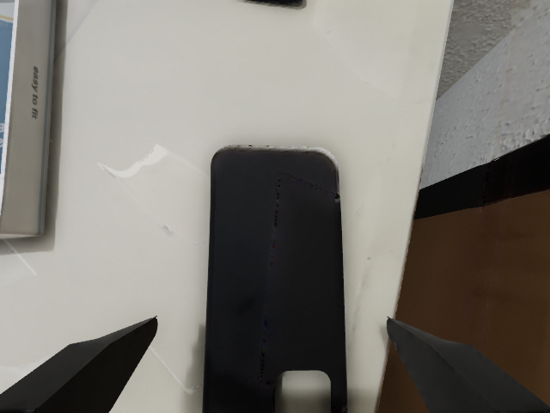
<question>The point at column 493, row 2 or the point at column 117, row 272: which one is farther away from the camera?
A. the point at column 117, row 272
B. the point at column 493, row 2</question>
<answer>B</answer>
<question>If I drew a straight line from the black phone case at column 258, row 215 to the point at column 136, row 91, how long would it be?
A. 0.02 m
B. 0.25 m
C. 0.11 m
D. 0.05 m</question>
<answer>C</answer>
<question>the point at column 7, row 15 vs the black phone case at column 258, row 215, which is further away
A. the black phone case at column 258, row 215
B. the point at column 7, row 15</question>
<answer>B</answer>
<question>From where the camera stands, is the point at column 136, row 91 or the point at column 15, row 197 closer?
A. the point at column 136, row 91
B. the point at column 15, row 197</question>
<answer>B</answer>
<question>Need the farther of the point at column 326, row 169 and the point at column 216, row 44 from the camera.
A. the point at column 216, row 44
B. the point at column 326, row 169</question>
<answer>A</answer>
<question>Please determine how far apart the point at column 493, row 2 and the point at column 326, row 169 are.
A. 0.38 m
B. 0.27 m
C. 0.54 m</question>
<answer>C</answer>
